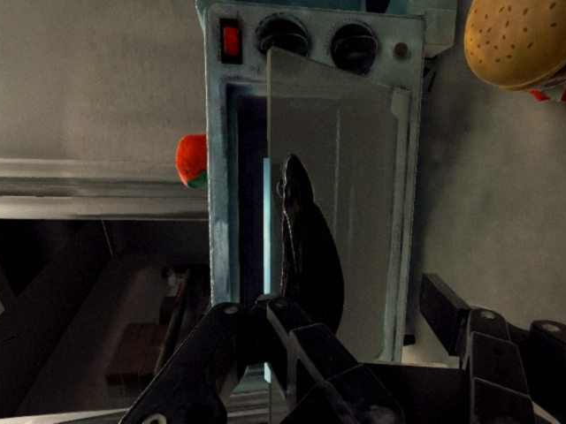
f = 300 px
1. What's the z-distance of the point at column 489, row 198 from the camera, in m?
0.215 m
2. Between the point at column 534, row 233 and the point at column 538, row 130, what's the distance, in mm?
62 mm
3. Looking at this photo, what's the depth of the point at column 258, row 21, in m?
0.224 m
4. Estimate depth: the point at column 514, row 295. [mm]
196 mm
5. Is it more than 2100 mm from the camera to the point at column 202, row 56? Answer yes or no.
No
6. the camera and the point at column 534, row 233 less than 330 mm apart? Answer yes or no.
Yes
